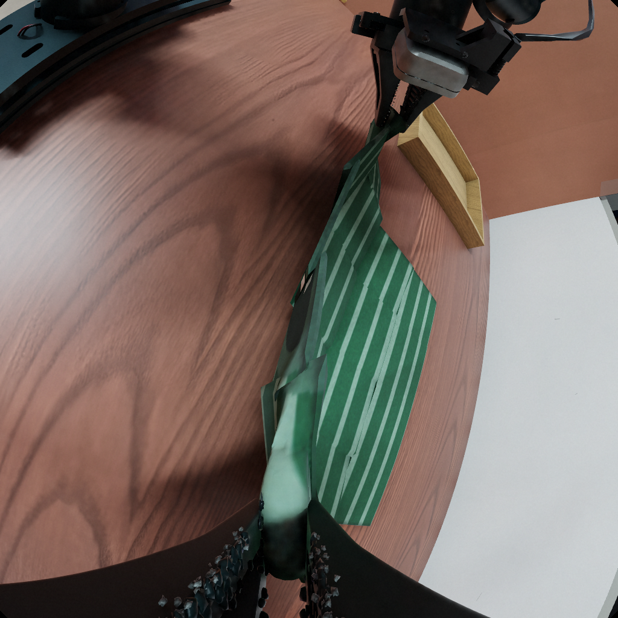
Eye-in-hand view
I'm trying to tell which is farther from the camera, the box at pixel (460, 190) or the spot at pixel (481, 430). the box at pixel (460, 190)
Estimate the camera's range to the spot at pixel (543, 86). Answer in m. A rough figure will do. 0.36 m
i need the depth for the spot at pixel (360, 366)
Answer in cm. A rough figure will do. 27 cm
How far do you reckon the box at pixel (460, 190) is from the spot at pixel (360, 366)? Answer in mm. 523 mm
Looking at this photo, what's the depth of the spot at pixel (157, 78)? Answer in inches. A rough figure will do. 6 in
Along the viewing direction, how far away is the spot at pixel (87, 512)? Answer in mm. 115 mm
